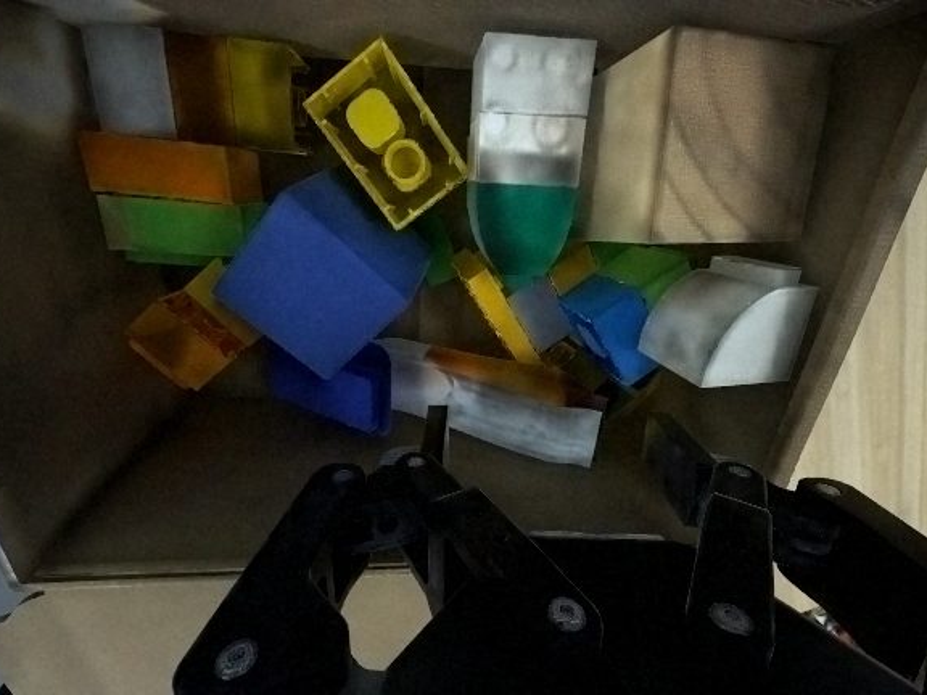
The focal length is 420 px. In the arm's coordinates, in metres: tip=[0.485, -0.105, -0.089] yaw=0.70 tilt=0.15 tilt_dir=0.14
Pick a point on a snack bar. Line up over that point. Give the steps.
Snack bar: pixel (522, 420)
Spot straight below the gripper: (542, 417)
Offset right in the picture ≈ -0.007 m
Offset up in the picture ≈ -0.004 m
Picture right, in the arm's axes = (cos(yaw), sin(yaw)) = (cos(0.70), sin(0.70)) = (0.765, 0.644)
Picture up, in the arm's axes = (-sin(yaw), cos(yaw)) = (-0.644, 0.765)
Move = offset right × picture right + offset up × picture up = -0.007 × (0.765, 0.644) + (-0.004) × (-0.644, 0.765) = (-0.003, -0.008) m
New position = tip + move = (0.485, -0.105) + (-0.003, -0.008) = (0.482, -0.113) m
Length of the move = √((-0.003)² + (-0.008)²) = 0.009 m
Lined up to begin with (within 0.02 m)? 0.009 < 0.02, so yes
